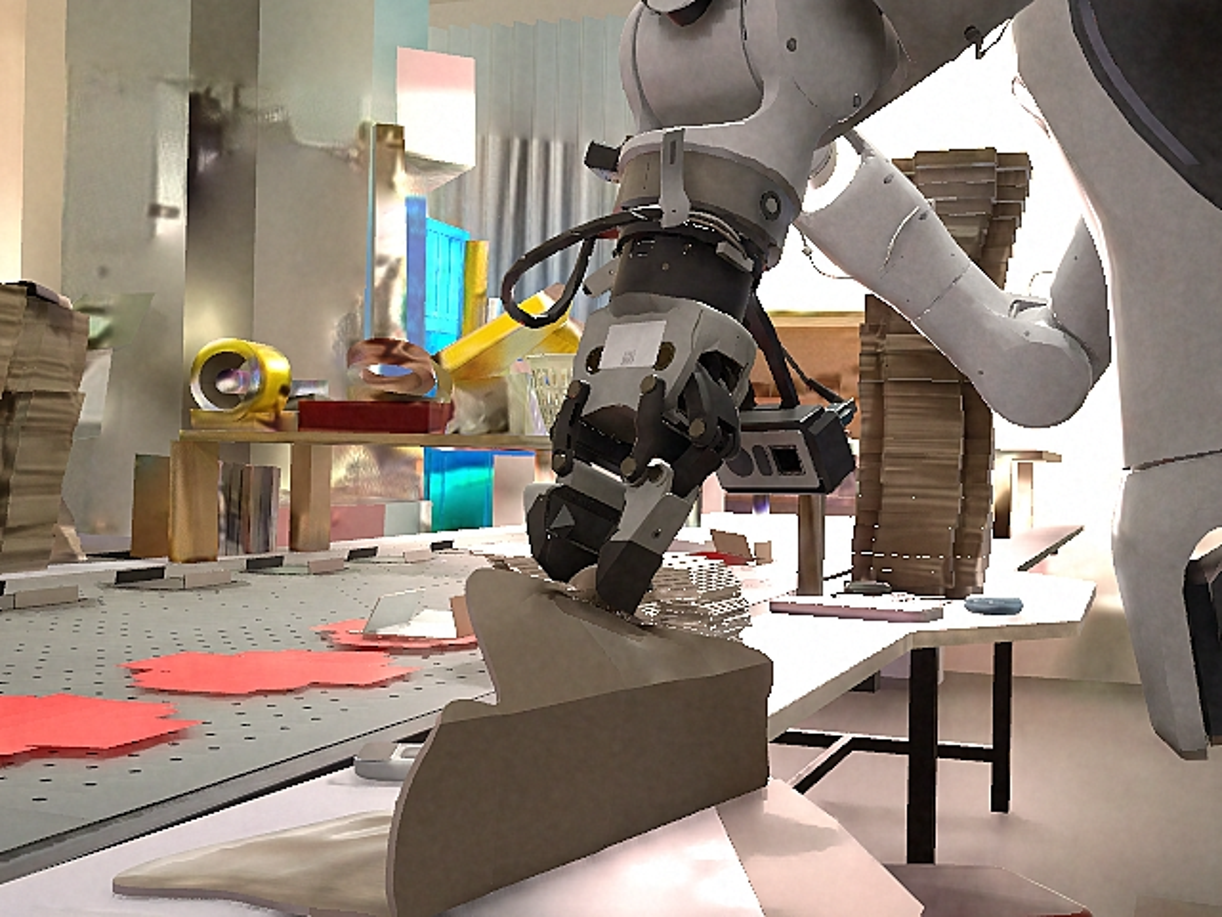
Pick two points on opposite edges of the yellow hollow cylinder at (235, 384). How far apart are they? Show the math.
True span ≈ 13.9 cm
Endpoints: (190, 384), (292, 384)
Span in pixels = 292 - 190 = 102 px
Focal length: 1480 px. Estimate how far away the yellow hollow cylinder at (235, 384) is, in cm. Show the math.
Depth = focal length × true span / span in pixels = 1480 × 13.9 / 102 = 201.7 cm
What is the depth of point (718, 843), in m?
0.58
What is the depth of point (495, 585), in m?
0.55
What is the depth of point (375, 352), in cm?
198.1
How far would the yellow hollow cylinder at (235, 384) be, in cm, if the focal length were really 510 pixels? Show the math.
Depth = focal length × true span / span in pixels = 510 × 13.9 / 102 = 69.5 cm
